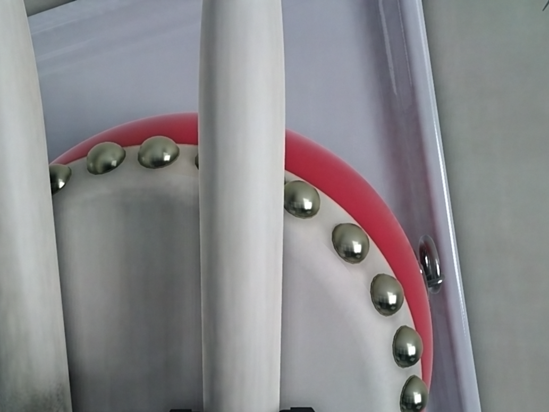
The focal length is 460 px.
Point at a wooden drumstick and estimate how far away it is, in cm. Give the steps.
Location: (232, 322)
Edge pixels: (200, 255), (282, 255)
Apparent size = 282 - 200 = 82 px
Actual size: about 1.4 cm
Distance from the camera = focal length * actual size / apparent size = 460 * 1.4 / 82 = 7.9 cm
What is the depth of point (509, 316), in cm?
19.9
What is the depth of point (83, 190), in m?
0.101
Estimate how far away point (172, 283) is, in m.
0.100
